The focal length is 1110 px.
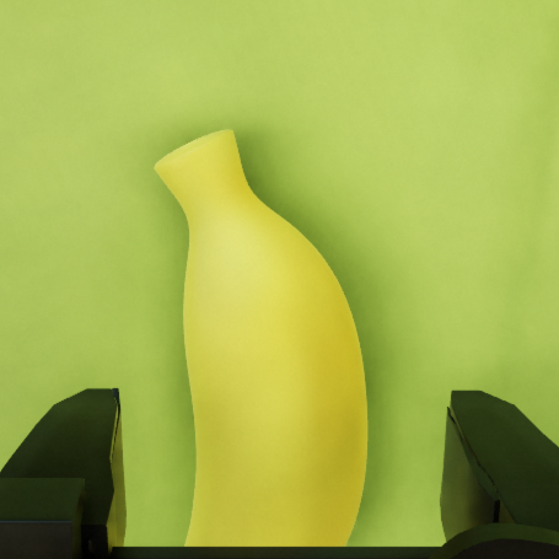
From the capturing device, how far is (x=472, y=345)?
0.213 metres

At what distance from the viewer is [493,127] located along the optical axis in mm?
199

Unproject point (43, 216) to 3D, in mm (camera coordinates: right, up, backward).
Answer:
(-44, 12, -203)

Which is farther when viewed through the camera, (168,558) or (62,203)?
(62,203)

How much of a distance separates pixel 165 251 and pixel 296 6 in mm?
50

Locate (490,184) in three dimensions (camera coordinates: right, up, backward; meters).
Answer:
(0.038, 0.017, -0.203)

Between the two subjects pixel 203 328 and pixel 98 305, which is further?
pixel 98 305

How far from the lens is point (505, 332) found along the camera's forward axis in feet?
0.696

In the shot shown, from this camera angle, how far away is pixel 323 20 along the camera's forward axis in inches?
7.62

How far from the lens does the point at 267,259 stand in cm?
18.4

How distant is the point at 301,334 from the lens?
184 millimetres

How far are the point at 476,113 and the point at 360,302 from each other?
1.61 inches

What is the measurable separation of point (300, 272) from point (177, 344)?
38 mm

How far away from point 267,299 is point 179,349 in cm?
3.6

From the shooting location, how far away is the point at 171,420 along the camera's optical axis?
0.217 meters

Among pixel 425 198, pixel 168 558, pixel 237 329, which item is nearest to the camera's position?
pixel 168 558

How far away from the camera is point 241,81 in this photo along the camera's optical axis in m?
0.196
